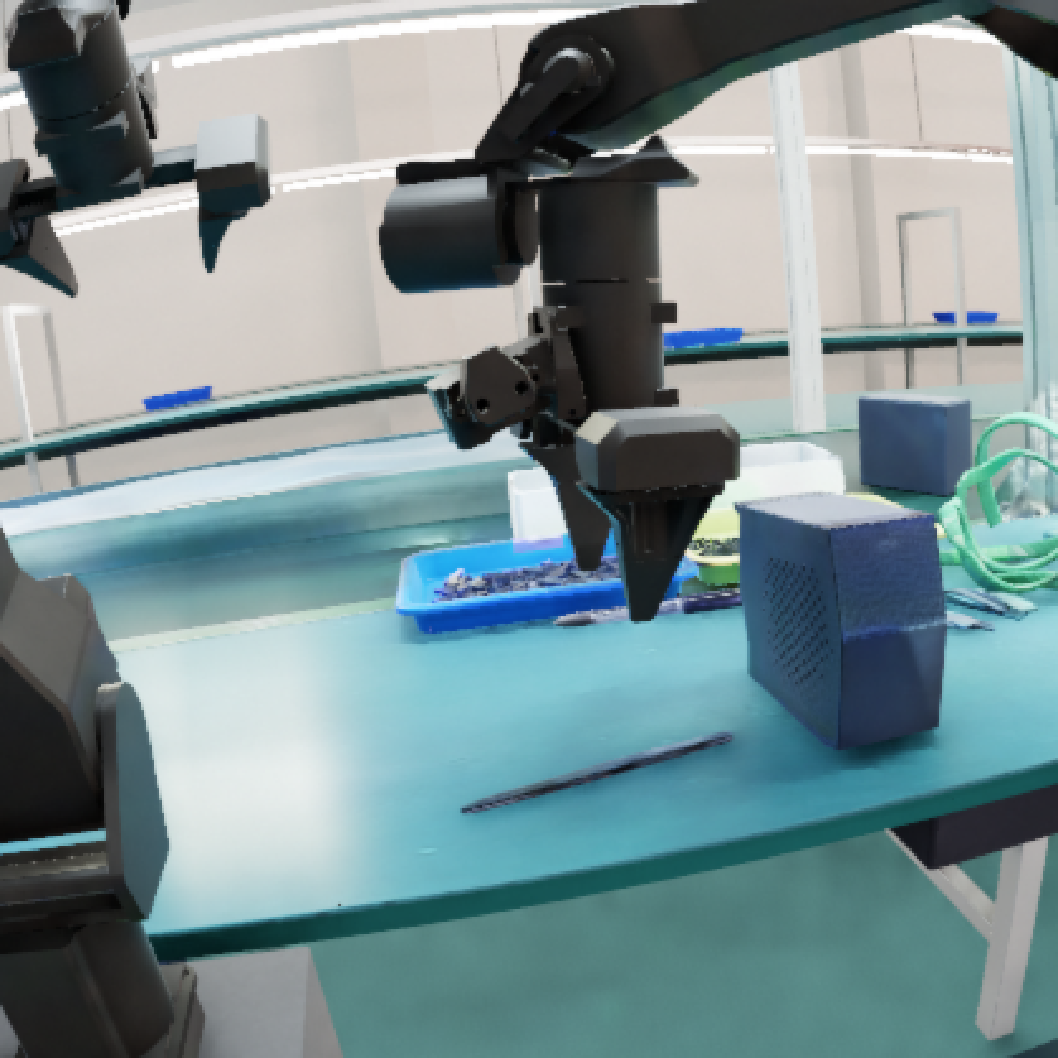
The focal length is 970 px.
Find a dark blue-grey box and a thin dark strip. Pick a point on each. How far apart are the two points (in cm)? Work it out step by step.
Dark blue-grey box: at (927, 427), depth ≈ 101.7 cm
Thin dark strip: at (498, 801), depth ≈ 47.3 cm
Gap across the image ≈ 52.8 cm
Depth gap = 101.7 − 47.3 = 54.4 cm
Straight-line distance = √(gap across the image² + depth gap²) = √(52.8² + 54.4²) = 75.8 cm
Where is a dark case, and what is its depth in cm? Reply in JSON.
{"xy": [837, 642], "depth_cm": 46.6}
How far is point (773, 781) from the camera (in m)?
0.473
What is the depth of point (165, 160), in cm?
45.5
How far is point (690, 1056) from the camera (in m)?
1.222
